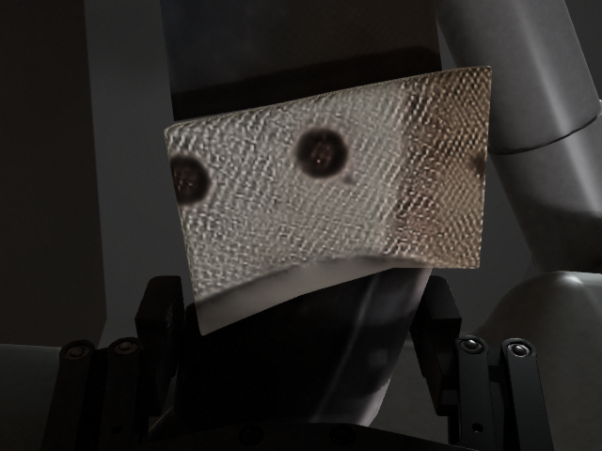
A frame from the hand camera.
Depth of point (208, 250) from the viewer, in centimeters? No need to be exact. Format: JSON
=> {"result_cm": 13}
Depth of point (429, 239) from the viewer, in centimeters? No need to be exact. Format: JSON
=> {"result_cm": 13}
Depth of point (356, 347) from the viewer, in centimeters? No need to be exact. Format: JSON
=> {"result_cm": 14}
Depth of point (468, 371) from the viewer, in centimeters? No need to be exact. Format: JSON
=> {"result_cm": 12}
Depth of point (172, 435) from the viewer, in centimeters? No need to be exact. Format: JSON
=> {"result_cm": 14}
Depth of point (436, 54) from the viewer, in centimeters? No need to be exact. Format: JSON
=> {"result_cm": 14}
